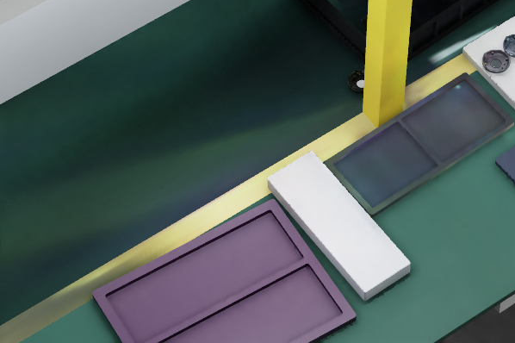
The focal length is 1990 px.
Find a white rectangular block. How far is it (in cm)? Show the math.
Location: (292, 184)
Opposite edges: (316, 244), (360, 205)
Size in pixels = √((360 - 316)² + (244 - 205)²) = 59 px
Actual size ≈ 8.6 cm
Distance = focal length · actual size / size in pixels = 1990 · 8.6 / 59 = 290.1 cm
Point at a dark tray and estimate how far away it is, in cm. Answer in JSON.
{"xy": [375, 166], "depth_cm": 293.6}
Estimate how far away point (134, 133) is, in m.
2.979
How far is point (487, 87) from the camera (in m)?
3.020
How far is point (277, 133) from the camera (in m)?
2.978
